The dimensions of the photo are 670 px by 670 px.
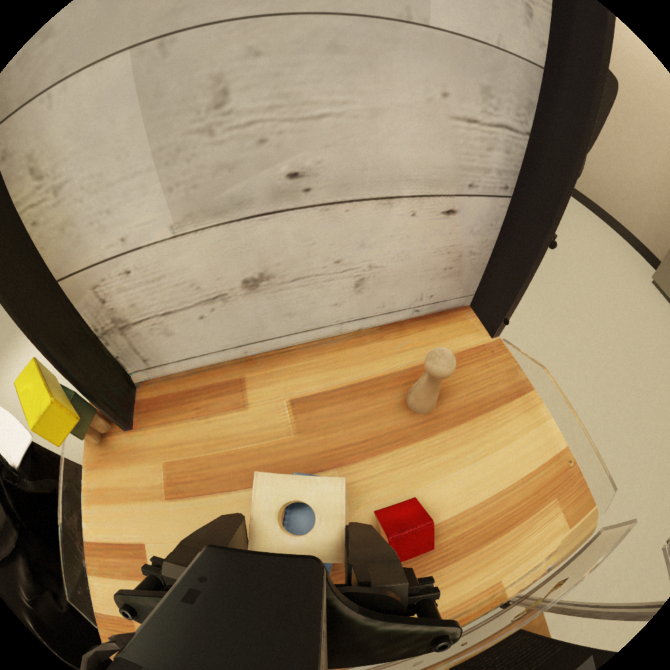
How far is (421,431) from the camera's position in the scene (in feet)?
0.641

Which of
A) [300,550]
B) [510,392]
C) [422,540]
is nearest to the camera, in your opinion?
[300,550]

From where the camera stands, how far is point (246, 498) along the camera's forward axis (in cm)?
16.5

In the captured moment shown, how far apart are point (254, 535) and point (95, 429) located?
0.177 m

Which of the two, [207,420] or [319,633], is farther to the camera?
[207,420]

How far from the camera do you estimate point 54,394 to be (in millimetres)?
120

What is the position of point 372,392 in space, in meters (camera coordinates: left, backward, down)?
(-0.028, -0.216, 0.043)

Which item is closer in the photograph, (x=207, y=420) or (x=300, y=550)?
(x=300, y=550)

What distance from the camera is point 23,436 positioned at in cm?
20.7

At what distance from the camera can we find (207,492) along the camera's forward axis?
16.6cm

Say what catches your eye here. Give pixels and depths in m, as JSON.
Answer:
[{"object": "yellow block", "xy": [51, 411], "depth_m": 0.113}, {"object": "red block", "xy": [402, 524], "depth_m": 0.142}]

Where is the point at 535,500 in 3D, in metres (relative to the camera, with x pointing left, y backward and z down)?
(-0.146, -0.154, 0.120)

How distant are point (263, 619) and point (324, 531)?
0.298 feet

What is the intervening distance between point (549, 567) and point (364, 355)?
22.7 cm

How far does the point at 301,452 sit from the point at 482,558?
0.145 m

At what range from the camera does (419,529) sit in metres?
0.137

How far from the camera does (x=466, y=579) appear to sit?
0.415 ft

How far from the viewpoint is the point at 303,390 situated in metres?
0.217
